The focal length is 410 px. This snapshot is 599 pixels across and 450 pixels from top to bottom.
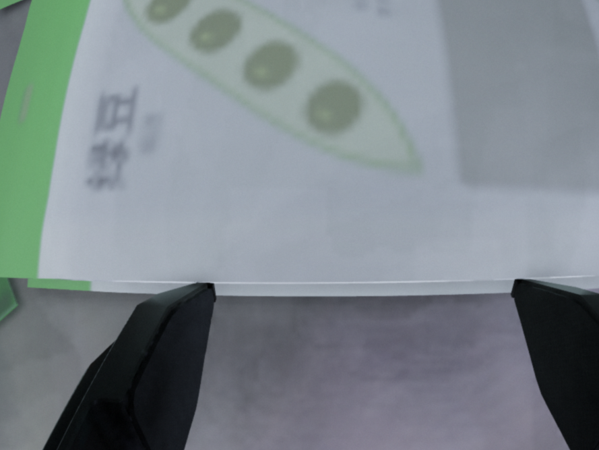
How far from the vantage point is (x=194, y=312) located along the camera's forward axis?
8.9 centimetres

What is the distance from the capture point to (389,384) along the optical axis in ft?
0.517

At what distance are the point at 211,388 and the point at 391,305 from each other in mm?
84

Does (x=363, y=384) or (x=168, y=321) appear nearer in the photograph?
(x=168, y=321)

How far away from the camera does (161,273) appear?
10.3cm

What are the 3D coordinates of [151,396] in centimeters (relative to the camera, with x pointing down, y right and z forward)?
(2.9, -2.6, 6.3)

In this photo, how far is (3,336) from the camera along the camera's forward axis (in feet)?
0.564

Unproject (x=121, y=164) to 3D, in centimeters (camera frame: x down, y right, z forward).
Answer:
(-1.7, -5.0, 10.8)

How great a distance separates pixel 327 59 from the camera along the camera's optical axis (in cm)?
10.9

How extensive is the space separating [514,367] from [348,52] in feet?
0.473

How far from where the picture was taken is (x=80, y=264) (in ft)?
0.344

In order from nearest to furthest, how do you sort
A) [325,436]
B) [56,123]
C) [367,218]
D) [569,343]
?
1. [569,343]
2. [367,218]
3. [56,123]
4. [325,436]

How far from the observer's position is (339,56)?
109 millimetres

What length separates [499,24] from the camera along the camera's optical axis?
0.108 m

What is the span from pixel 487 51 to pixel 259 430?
165 mm

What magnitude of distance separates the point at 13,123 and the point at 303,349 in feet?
0.492

